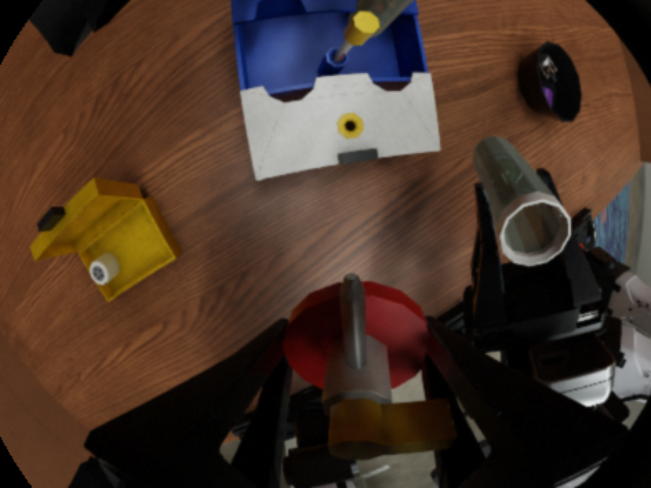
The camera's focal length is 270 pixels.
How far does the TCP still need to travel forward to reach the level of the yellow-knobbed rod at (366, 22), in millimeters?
105 millimeters

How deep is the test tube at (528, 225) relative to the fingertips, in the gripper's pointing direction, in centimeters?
5.8 centimeters

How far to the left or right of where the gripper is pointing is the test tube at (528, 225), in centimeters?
Right 10.4 centimeters

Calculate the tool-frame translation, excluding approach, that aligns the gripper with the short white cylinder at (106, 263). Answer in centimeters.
Left 27.7 centimeters and down 3.7 centimeters

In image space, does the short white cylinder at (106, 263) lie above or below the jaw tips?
Above

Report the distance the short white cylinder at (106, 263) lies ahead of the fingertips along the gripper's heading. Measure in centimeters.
10.9 centimeters

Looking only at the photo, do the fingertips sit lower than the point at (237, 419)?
No

